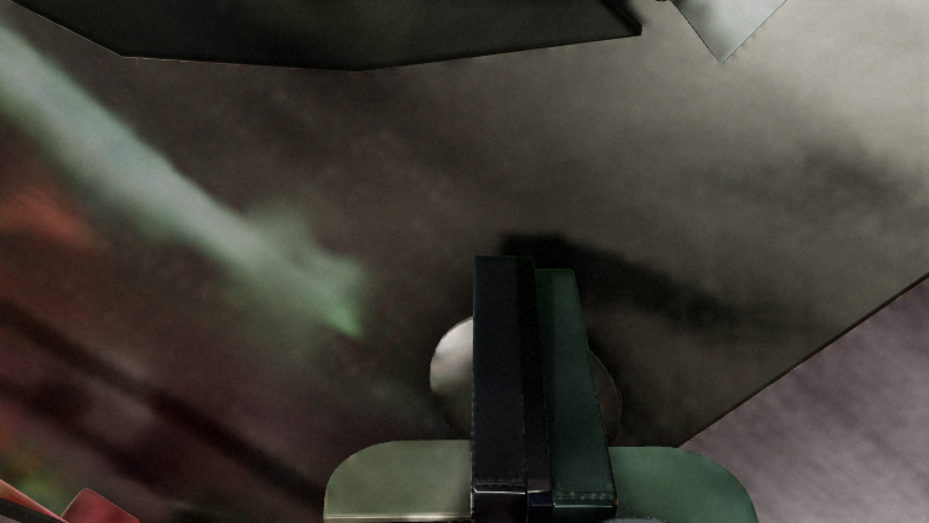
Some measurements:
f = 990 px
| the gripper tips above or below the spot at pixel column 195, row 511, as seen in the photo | above |
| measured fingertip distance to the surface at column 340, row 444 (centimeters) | 3.7 |
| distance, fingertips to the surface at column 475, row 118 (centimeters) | 2.5 |
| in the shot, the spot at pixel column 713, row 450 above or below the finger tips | below |
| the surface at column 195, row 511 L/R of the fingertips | left |
